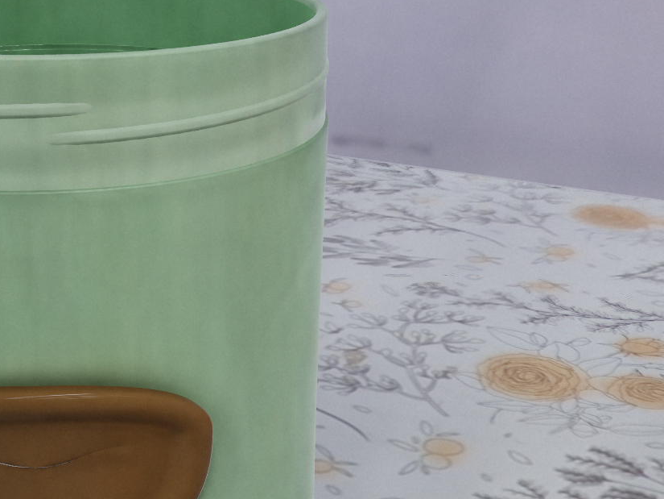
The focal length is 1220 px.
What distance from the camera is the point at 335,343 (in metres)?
0.469

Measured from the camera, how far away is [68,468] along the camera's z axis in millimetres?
202

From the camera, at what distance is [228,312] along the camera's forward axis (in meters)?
0.208

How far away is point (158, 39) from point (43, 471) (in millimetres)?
114

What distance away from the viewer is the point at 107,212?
7.45 inches

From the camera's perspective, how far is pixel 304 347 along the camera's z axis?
0.233m

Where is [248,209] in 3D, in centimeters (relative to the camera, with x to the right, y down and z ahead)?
(-1.4, -0.7, 20.4)

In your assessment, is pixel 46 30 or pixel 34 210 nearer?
pixel 34 210

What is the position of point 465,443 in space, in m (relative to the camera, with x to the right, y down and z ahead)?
(0.043, 0.063, 0.397)

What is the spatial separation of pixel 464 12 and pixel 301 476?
506 millimetres

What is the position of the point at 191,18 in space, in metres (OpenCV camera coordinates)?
(-0.031, -0.051, 0.273)

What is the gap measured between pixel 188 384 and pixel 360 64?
553 mm

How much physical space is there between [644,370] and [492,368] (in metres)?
0.056

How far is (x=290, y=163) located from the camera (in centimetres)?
21.1

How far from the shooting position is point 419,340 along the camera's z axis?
47.3 centimetres

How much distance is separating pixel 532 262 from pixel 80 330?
1.272ft

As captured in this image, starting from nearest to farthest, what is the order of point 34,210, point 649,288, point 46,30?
1. point 34,210
2. point 46,30
3. point 649,288

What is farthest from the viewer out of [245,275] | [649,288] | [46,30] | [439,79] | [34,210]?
[439,79]

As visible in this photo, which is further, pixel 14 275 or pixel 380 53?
pixel 380 53

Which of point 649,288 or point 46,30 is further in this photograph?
point 649,288

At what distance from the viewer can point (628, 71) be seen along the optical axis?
683 mm

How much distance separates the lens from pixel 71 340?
19.5cm

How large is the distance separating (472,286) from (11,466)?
13.71 inches
